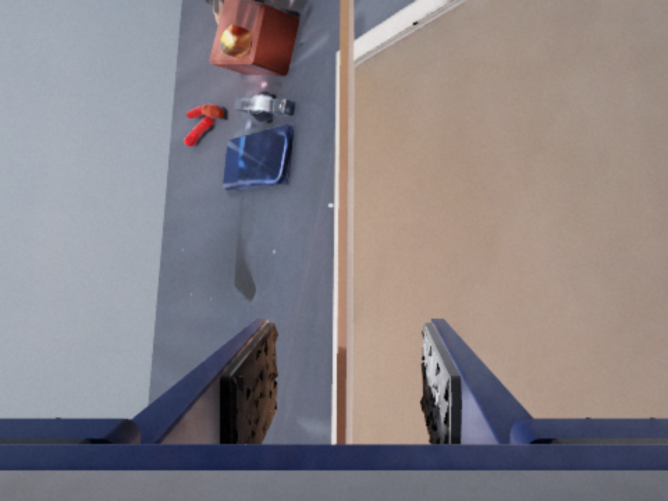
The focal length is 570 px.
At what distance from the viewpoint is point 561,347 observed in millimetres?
326

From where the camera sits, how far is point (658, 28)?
11.72 inches

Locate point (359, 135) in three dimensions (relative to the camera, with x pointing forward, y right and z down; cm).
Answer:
(50.8, 2.3, -10.3)

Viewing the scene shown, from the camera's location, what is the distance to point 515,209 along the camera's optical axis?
1.190 ft

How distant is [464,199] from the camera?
15.74 inches

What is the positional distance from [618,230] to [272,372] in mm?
236

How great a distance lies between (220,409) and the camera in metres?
0.107

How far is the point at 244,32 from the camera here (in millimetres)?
615

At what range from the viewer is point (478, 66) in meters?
0.401

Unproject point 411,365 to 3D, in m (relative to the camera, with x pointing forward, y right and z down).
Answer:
(0.426, 0.059, 0.087)

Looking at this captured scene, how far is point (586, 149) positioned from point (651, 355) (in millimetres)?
122

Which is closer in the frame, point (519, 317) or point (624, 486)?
point (624, 486)

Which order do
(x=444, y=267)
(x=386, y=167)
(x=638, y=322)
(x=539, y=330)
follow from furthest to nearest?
1. (x=386, y=167)
2. (x=444, y=267)
3. (x=539, y=330)
4. (x=638, y=322)

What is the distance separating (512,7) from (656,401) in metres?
0.266

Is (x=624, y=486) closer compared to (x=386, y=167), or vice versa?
(x=624, y=486)

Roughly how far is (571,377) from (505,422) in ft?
0.882

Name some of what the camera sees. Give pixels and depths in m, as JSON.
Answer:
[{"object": "light brown backing board", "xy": [344, 117], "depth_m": 0.159}, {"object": "silver watch", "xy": [266, 109], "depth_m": 0.650}, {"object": "blue slab", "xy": [263, 152], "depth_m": 0.654}]

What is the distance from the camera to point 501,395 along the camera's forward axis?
91 millimetres
